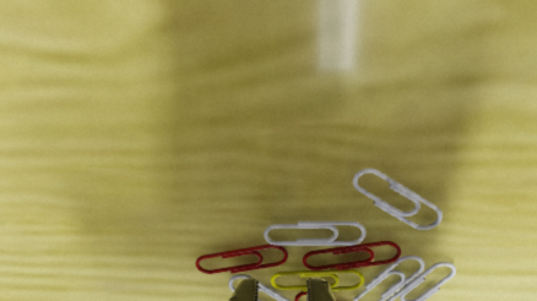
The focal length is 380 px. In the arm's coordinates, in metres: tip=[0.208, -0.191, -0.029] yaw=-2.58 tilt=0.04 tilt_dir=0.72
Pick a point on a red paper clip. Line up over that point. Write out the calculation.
Red paper clip: pixel (283, 250)
Spot straight below the gripper: (284, 251)
Error right in the picture ≈ 0.001 m
Error up in the picture ≈ 0.001 m
Picture right, in the arm's axes = (cos(yaw), sin(yaw)) = (cos(-2.58), sin(-2.58)) = (-0.846, -0.533)
Picture up, in the arm's axes = (-sin(yaw), cos(yaw)) = (0.533, -0.846)
Move = error right × picture right + error up × picture up = 0.001 × (-0.846, -0.533) + 0.001 × (0.533, -0.846) = (0.000, -0.001) m
Goal = tip + move = (0.208, -0.191) + (0.000, -0.001) = (0.208, -0.192) m
Distance to move = √(0.000² + (-0.001)²) = 0.001 m
Lined up already (within 0.02 m)? 0.001 < 0.02, so yes
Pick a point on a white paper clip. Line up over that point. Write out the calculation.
White paper clip: pixel (286, 300)
Spot straight below the gripper: (284, 251)
Error right in the picture ≈ 0.001 m
Error up in the picture ≈ -0.022 m
Picture right, in the arm's axes = (cos(yaw), sin(yaw)) = (cos(-2.58), sin(-2.58)) = (-0.846, -0.533)
Picture up, in the arm's axes = (-sin(yaw), cos(yaw)) = (0.533, -0.846)
Move = error right × picture right + error up × picture up = 0.001 × (-0.846, -0.533) + (-0.022) × (0.533, -0.846) = (-0.013, 0.018) m
Goal = tip + move = (0.208, -0.191) + (-0.013, 0.018) = (0.195, -0.173) m
Distance to move = √((-0.013)² + 0.018²) = 0.022 m
Lined up already (within 0.02 m)? 0.022 ≥ 0.02, so no
